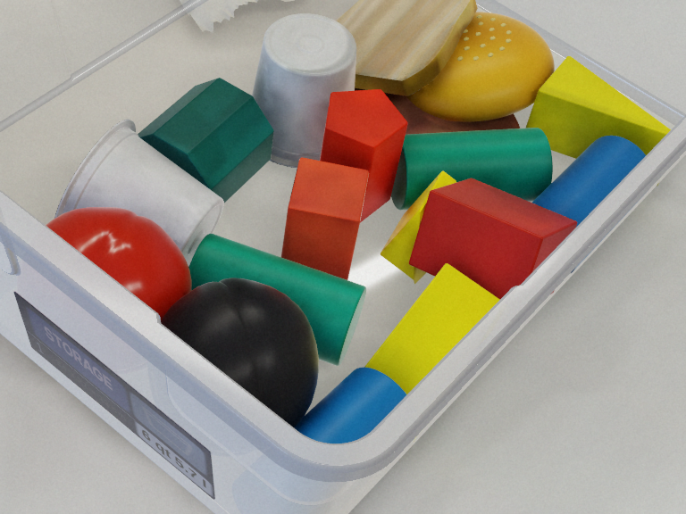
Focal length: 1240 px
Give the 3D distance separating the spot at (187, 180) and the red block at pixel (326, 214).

2 in

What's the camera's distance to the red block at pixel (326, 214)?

17 in

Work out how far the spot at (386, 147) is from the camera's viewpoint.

18 in

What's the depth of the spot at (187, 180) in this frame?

17 in

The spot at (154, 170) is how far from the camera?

17 in

